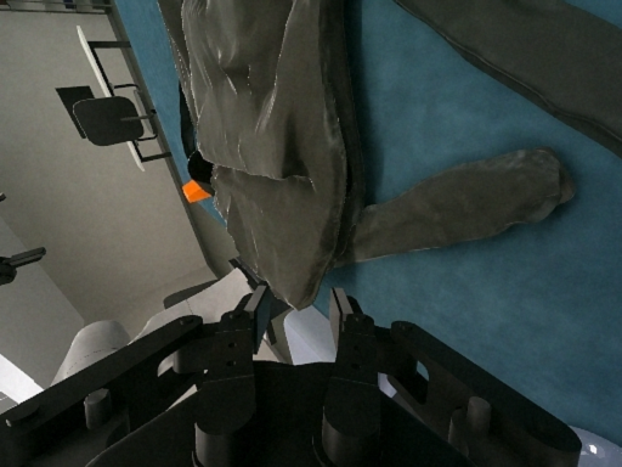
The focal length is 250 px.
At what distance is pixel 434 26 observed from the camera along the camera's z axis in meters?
0.120

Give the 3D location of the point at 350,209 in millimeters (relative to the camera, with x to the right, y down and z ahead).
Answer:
(32, -19, 199)

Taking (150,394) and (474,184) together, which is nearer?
(150,394)

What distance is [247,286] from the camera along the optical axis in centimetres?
61.5

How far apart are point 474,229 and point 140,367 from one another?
158 millimetres

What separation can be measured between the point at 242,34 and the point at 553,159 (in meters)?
0.219

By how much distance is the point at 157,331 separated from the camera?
0.307 ft

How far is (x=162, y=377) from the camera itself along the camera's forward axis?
0.097m

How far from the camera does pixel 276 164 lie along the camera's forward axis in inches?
7.29

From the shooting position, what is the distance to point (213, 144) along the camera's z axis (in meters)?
0.307

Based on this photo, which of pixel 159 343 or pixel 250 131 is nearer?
pixel 159 343

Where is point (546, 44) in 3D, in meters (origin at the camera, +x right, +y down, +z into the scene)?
(0.090, -0.072, 0.095)

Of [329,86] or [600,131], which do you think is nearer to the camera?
[600,131]

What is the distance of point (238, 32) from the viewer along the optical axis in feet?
0.647

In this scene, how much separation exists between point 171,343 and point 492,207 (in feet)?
0.497

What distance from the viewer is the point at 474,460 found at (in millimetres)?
58

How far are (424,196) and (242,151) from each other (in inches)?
6.92
